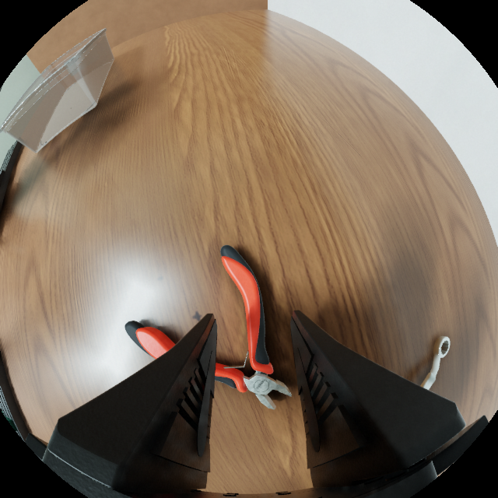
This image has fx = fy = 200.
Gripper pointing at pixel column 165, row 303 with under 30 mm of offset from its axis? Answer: Nope
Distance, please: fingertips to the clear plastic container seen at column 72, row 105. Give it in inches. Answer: 15.0 in
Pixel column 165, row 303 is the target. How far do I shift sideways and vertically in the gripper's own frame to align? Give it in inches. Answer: 2.4 in left and 0.8 in down
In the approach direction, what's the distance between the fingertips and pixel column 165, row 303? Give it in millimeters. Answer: 35 mm
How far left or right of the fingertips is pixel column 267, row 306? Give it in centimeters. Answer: 1.0 cm right
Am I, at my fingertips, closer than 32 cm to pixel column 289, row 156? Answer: Yep
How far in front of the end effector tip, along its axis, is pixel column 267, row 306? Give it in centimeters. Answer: 3.3 cm
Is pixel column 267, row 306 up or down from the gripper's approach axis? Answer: Down
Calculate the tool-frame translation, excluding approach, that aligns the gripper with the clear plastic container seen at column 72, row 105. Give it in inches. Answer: 10.6 in left and 7.7 in up
